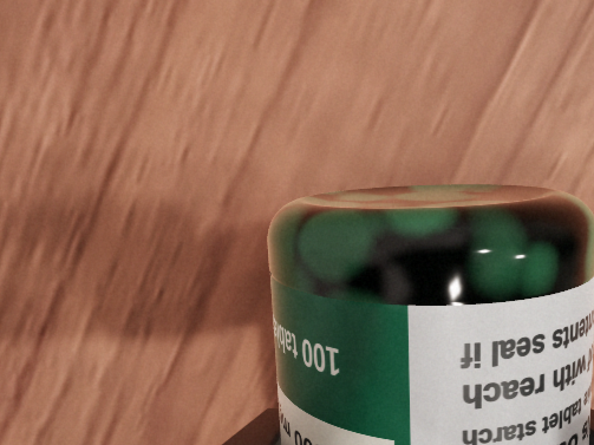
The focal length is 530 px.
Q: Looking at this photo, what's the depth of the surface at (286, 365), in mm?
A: It's 76 mm away.
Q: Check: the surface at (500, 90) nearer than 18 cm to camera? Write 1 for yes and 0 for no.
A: 1
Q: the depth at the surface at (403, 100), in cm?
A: It's roughly 13.5 cm from the lens.
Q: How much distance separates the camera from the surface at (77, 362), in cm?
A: Roughly 15.2 cm from the viewpoint.
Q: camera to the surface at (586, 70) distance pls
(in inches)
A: Approximately 5.2 in.
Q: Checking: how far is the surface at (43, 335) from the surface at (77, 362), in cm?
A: 1.2 cm
